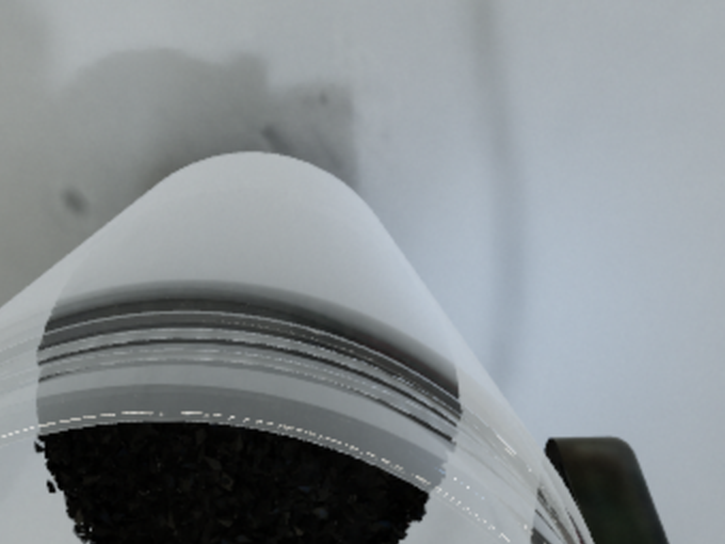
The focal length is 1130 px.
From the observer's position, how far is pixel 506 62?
25.6 cm

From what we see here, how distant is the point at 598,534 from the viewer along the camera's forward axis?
9.2 centimetres

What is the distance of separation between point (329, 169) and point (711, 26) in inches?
3.59

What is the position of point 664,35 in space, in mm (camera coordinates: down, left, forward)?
(-53, -67, 257)

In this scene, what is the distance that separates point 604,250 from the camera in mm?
264

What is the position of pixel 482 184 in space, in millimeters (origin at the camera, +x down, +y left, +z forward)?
(-20, -27, 260)

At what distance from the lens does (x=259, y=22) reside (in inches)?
9.89

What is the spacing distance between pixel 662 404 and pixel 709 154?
59 mm

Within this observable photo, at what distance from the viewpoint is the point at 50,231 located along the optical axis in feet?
0.841

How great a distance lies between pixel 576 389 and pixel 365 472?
11.2 cm

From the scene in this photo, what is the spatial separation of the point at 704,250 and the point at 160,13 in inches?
5.32

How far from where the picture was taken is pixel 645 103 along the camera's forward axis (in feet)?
0.851

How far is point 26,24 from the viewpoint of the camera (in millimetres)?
248

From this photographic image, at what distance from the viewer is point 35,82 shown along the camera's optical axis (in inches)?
9.86

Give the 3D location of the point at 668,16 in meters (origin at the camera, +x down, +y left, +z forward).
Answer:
(-0.057, -0.068, 0.256)

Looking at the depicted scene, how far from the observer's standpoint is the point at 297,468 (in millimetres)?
167
